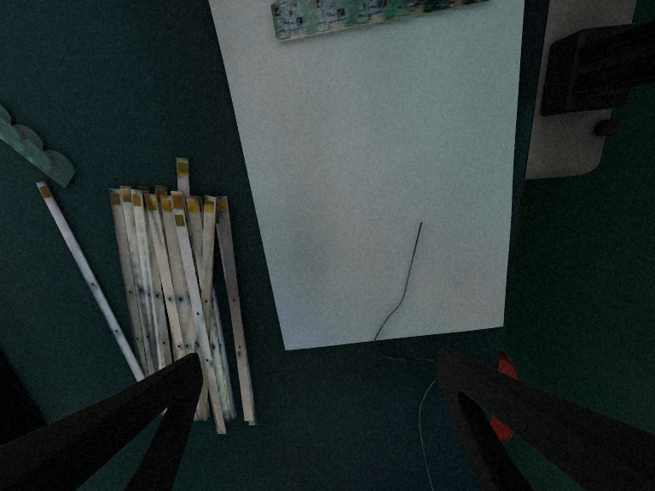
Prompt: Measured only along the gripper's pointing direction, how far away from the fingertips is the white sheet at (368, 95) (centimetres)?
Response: 14.1 cm

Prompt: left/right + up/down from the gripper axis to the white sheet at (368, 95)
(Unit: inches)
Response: Right: 1.5 in / up: 4.5 in

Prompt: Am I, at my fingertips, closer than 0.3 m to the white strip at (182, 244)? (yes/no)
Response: Yes

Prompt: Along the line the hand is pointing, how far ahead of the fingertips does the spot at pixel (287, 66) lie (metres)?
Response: 0.141 m

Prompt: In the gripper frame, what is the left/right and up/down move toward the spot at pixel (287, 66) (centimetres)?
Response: Left: 2.0 cm / up: 13.2 cm

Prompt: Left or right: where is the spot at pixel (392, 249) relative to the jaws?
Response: Right

